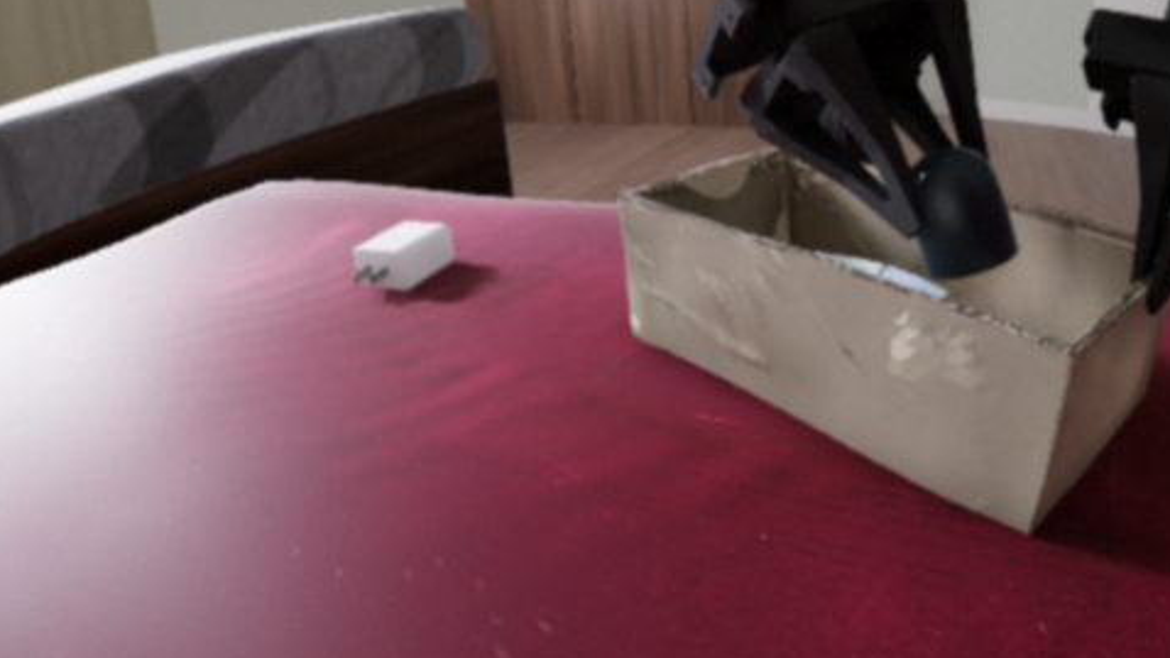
Q: With the gripper opened to 10 cm, will the large white charger fit between the fingers? Write 1 for yes and 0 for no.
A: 1
Q: quick check: the large white charger or the dark blue domed capsule closer to cam?
A: the dark blue domed capsule
